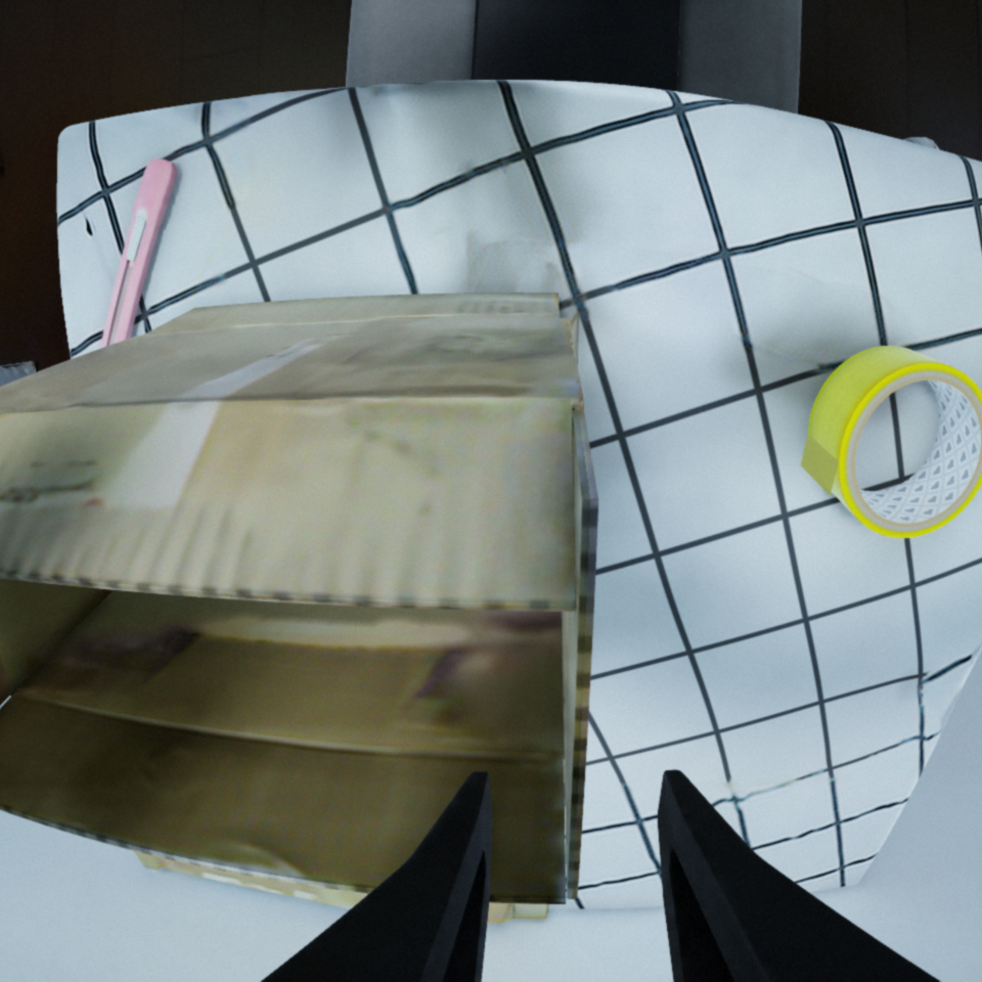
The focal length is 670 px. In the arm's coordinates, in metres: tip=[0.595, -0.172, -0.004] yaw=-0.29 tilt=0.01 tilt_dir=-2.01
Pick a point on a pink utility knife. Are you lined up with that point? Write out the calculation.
Pink utility knife: at (129, 276)
Spot straight below the gripper: (575, 782)
Error right in the image ≈ -0.232 m
Error up in the image ≈ 0.092 m
Image right, in the arm's axes = (cos(yaw), sin(yaw)) = (cos(-0.29), sin(-0.29)) = (0.958, -0.286)
Image up, in the arm's axes = (-sin(yaw), cos(yaw)) = (0.286, 0.958)
Move = error right × image right + error up × image up = -0.232 × (0.958, -0.286) + 0.092 × (0.286, 0.958) = (-0.196, 0.154) m
Target = tip + move = (0.595, -0.172) + (-0.196, 0.154) = (0.399, -0.018) m
Length of the move = √((-0.196)² + 0.154²) = 0.249 m
Lined up (within 0.02 m)? 0.249 ≥ 0.02, so no
